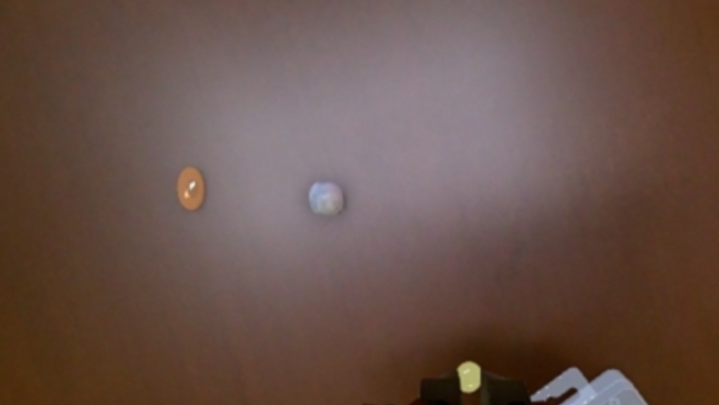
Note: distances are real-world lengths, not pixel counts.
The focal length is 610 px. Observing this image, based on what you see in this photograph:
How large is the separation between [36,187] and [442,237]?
0.591 feet

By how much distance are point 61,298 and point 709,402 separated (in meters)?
0.30

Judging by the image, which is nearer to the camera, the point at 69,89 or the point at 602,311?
the point at 602,311

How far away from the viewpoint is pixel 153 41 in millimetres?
291

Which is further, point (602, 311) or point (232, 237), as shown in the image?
point (232, 237)

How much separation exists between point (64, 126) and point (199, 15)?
0.251 feet

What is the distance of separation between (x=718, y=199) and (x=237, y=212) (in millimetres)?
220

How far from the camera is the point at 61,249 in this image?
0.30 m

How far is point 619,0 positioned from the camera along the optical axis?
0.855 feet

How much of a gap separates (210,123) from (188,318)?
88 millimetres

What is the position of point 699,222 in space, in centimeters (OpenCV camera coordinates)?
(15.7, 0.9, 25.8)

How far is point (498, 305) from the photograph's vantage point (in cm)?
27.2

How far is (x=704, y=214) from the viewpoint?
0.26 m

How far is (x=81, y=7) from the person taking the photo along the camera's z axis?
0.29 metres

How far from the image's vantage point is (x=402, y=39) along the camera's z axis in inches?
10.83

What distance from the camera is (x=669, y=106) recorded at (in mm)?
258

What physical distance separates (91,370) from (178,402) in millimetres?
41

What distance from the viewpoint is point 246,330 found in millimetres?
289

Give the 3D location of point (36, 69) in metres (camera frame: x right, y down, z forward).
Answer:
(-0.135, -0.056, 0.298)

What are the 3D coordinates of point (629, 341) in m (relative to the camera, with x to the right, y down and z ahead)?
(0.126, 0.065, 0.264)
